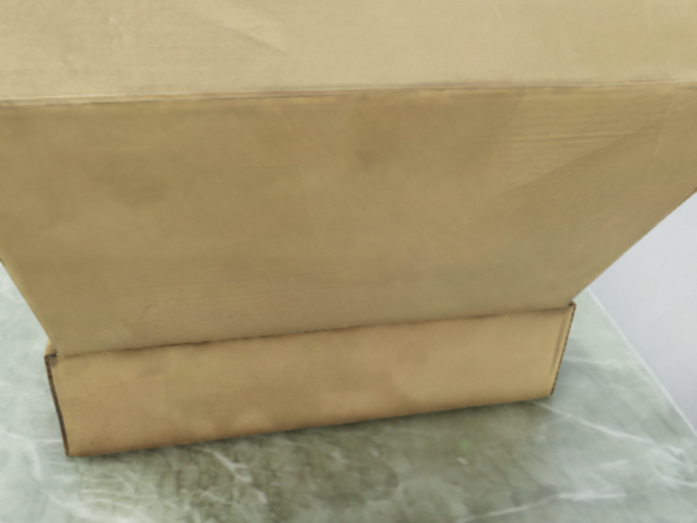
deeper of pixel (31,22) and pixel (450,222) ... Pixel (450,222).
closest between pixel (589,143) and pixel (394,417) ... Pixel (589,143).
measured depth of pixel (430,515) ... 12.9 inches.
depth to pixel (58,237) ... 8.8 inches.
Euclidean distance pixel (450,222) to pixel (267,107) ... 3.9 inches.
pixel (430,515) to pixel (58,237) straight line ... 8.1 inches.
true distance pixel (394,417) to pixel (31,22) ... 10.8 inches.
